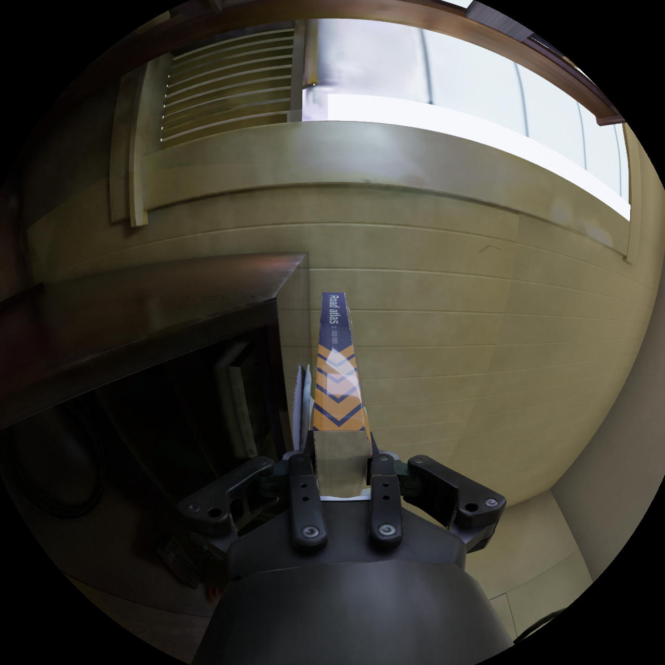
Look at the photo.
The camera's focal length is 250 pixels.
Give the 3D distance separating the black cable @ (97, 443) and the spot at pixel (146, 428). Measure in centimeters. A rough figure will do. I'd say 10 centimetres.
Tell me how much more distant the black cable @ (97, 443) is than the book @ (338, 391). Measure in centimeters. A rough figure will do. I'd say 5 centimetres.
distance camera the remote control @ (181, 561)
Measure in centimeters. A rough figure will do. It's roughly 25 centimetres from the lens.
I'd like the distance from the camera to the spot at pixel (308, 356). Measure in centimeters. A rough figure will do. Its depth is about 43 centimetres.
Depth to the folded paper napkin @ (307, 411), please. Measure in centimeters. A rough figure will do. Looks like 32 centimetres.
